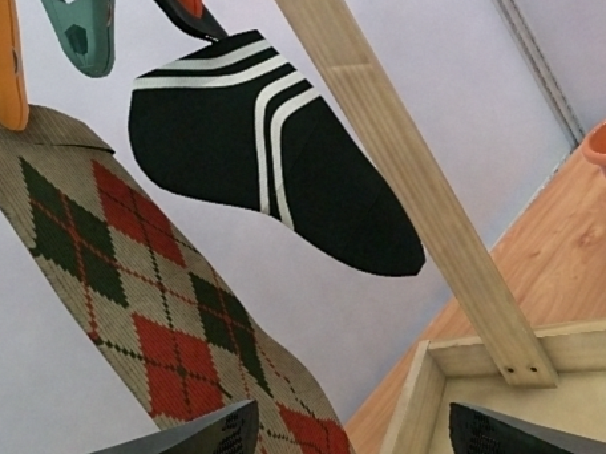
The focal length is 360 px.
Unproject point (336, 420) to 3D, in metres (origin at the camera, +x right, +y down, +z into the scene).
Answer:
(0.020, 0.102, 0.198)

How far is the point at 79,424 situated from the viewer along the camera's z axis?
1.341 feet

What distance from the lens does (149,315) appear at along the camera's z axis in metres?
0.15

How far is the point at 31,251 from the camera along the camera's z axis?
126 mm

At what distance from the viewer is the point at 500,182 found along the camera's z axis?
2.214ft

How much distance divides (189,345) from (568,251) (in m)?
0.54

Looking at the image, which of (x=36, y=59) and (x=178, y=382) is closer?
(x=178, y=382)

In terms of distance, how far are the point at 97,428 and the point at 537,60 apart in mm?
984

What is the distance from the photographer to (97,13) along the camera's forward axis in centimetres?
14.6

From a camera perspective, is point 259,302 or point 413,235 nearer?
point 413,235

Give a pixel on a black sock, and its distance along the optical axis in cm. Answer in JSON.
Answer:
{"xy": [238, 151], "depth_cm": 15.7}

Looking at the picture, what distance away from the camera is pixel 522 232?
1.959ft

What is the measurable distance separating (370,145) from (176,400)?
238mm

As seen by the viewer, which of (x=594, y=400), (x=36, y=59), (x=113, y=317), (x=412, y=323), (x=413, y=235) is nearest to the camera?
(x=113, y=317)

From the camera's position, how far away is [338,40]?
0.899 feet

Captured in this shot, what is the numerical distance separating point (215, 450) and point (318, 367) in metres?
0.45

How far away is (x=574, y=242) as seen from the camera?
1.609 ft

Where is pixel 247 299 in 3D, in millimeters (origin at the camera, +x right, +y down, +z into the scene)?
(-65, 90, 478)
